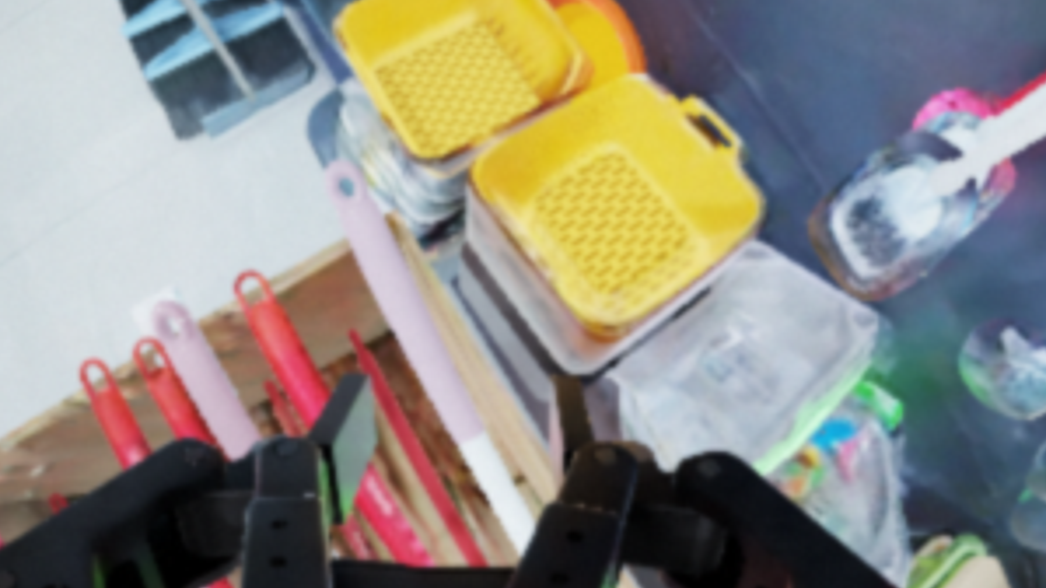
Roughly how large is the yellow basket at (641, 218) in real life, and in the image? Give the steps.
Actual size ≈ 20.3 cm
Edges: (563, 105), (695, 278)
Size in pixels = sqrt((695 - 563)^2 + (278 - 105)^2) = 218 px
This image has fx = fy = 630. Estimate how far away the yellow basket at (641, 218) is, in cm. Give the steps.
Depth = focal length * actual size / size in pixels = 630 * 20.3 / 218 = 58.7 cm
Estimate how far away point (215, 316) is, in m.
0.291
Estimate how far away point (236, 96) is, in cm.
107.4
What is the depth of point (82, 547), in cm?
7.1
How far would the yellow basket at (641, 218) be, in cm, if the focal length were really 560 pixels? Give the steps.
Depth = focal length * actual size / size in pixels = 560 * 20.3 / 218 = 52.1 cm
